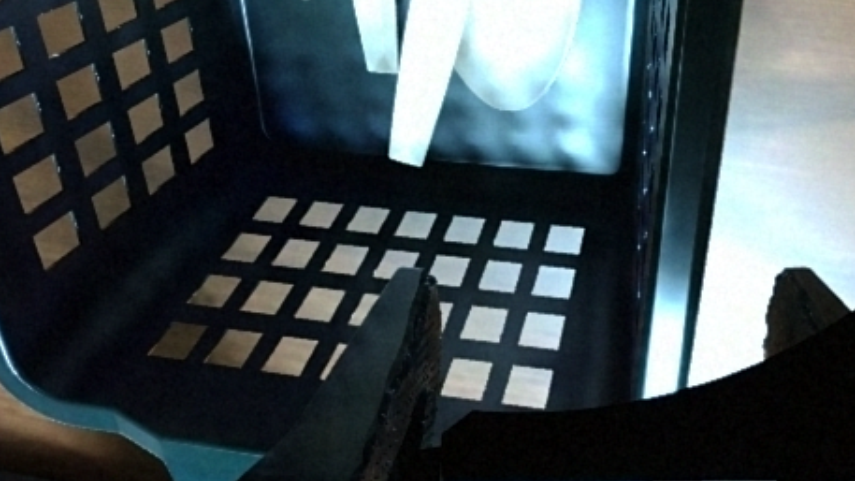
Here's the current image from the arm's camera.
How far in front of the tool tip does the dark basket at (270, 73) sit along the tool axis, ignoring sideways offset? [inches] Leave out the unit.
3.8
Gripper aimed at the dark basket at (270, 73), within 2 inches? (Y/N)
N
